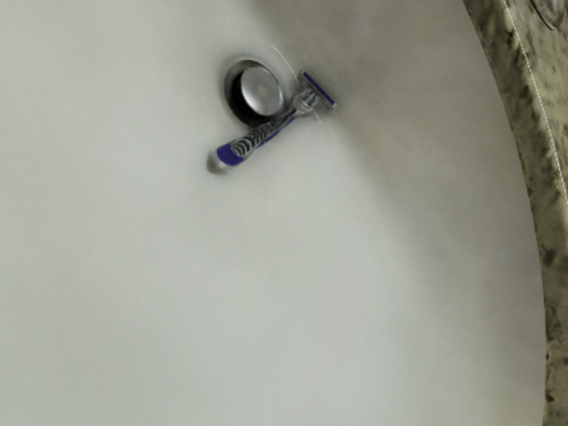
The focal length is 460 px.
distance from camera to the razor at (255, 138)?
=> About 304 mm.
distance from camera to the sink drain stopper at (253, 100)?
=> About 317 mm.
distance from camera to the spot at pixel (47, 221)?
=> About 200 mm.
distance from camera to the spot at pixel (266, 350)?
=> About 268 mm.
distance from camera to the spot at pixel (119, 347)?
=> About 204 mm.
